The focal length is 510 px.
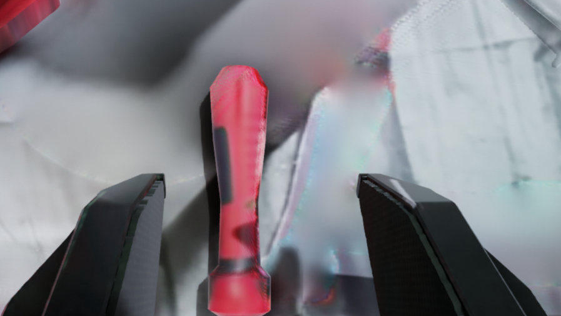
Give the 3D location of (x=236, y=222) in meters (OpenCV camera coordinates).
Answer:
(-0.011, 0.016, 0.130)

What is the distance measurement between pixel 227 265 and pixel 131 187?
1.77 inches

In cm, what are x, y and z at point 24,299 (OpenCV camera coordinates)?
(-3.4, 1.9, 6.9)

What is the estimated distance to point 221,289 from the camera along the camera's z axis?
126 mm

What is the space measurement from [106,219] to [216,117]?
64 mm

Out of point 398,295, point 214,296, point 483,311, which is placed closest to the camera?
point 483,311

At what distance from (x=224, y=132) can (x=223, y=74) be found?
1.6 centimetres

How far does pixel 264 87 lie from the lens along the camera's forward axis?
137 millimetres

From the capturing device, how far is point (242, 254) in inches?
5.06

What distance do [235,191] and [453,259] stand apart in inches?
2.78

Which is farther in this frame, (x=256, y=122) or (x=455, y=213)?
(x=256, y=122)

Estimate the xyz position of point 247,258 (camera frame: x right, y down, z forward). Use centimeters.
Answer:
(-0.8, 2.5, 12.9)

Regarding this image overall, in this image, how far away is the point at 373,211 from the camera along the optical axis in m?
0.10

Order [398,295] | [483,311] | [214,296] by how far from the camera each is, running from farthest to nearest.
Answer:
[214,296] > [398,295] > [483,311]

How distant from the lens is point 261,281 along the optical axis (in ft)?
0.42

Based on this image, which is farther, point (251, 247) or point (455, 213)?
point (251, 247)

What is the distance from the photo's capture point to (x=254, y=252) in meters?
0.13

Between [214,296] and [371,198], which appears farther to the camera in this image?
[214,296]

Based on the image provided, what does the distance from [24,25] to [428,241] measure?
0.390 ft

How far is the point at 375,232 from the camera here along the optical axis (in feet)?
0.32

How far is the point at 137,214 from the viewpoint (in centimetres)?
7.8

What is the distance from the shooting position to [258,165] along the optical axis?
0.440 feet
